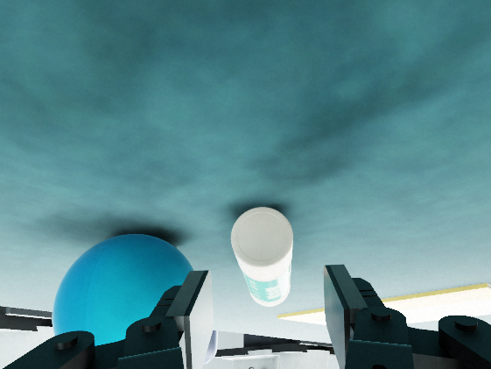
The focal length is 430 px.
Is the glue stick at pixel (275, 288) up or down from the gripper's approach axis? Down
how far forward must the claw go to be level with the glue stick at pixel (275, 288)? 60 mm
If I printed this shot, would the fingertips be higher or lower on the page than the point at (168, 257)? Lower
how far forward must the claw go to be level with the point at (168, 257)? 44 mm
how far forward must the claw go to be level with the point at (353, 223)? 56 mm
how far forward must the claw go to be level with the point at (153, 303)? 27 mm
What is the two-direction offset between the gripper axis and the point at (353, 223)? 40 mm right, then 12 mm up
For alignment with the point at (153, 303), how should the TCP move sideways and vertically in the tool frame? 46 mm left, then 13 mm down
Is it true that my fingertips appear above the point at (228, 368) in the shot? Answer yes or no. Yes
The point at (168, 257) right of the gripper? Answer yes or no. No
